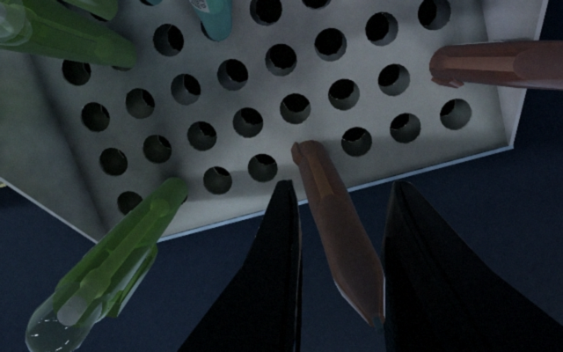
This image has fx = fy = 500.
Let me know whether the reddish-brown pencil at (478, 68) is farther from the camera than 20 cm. No.
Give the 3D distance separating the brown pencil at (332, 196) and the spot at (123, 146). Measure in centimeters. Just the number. 9.6
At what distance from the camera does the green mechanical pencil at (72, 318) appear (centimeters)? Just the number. 8.6
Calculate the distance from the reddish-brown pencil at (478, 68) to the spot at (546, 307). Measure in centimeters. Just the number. 15.6
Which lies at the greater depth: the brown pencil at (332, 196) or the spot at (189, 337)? brown pencil at (332, 196)
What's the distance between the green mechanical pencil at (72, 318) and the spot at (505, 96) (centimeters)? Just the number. 14.5
